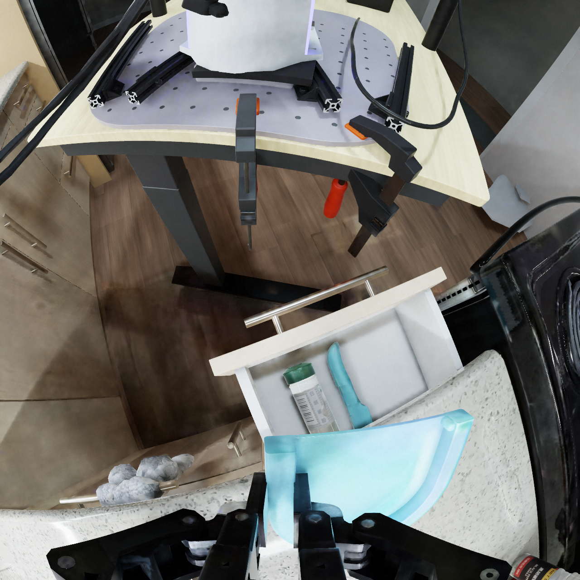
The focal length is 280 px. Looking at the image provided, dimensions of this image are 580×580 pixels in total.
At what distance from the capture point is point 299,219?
1262 mm

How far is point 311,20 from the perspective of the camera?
0.695 feet

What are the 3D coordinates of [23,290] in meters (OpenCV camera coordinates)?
(-0.703, 0.001, 0.513)

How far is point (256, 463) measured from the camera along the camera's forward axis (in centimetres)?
36.8

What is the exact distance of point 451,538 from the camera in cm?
19.7

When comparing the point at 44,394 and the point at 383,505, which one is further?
the point at 44,394

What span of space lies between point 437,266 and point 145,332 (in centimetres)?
136.5

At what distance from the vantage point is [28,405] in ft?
1.336

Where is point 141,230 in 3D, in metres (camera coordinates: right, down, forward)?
(-0.697, -0.279, 1.184)

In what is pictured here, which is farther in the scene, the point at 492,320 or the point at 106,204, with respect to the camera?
the point at 106,204

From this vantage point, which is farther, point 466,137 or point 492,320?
point 466,137

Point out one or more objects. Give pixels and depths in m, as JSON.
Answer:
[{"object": "blue knife", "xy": [345, 390], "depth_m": 0.372}]

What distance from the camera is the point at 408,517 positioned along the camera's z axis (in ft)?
0.425

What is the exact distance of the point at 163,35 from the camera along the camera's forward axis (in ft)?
1.058

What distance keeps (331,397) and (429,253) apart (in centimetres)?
114.6

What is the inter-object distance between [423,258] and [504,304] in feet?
3.624

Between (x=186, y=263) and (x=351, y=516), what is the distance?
45.54 inches

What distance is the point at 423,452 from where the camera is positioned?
0.435ft
